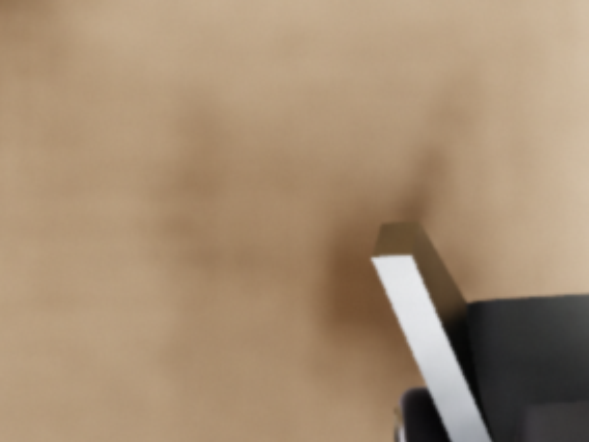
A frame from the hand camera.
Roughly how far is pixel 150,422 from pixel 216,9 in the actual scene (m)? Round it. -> roughly 0.05 m
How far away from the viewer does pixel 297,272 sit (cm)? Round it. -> About 18 cm from the camera.
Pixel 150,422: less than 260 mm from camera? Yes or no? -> Yes
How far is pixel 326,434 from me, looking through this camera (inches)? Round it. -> That's 7 in.
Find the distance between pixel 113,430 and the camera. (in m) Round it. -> The camera is 0.18 m from pixel 113,430.
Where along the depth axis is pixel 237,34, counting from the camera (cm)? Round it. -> The depth is 18 cm.
